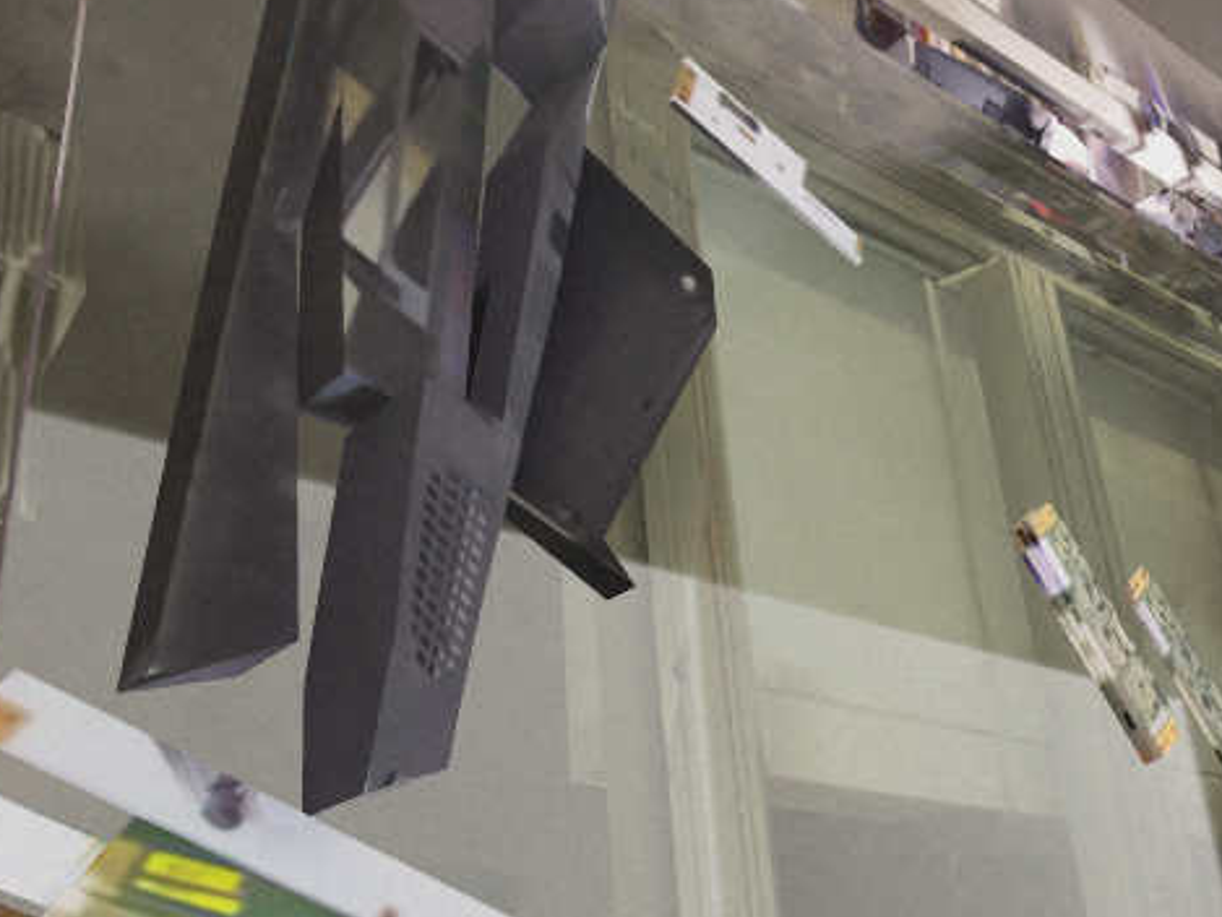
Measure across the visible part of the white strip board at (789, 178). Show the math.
Real span ~ 14.8 cm
Edges: (677, 80), (861, 241)
Span in the image = sqrt((861 - 677)**2 + (241 - 80)**2) = 244 px
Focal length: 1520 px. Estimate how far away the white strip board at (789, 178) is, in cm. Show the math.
Depth = focal length * real span / span in the image = 1520 * 14.8 / 244 = 92.2 cm
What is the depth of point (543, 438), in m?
0.64
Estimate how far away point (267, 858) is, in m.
0.49
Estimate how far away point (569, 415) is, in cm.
65.5
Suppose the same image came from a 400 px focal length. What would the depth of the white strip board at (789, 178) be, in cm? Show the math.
Depth = focal length * real span / span in the image = 400 * 14.8 / 244 = 24.3 cm
